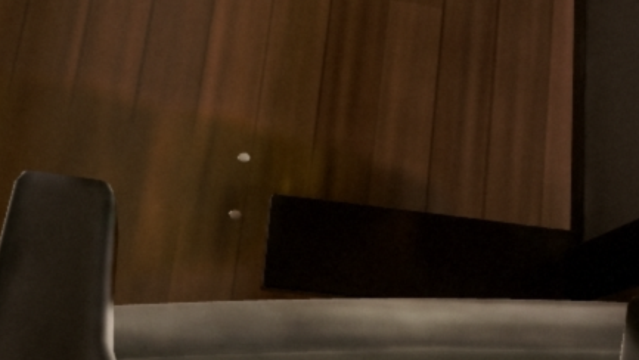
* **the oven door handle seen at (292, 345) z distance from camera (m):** 0.211
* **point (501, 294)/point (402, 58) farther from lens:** point (402, 58)
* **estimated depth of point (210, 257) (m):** 0.998
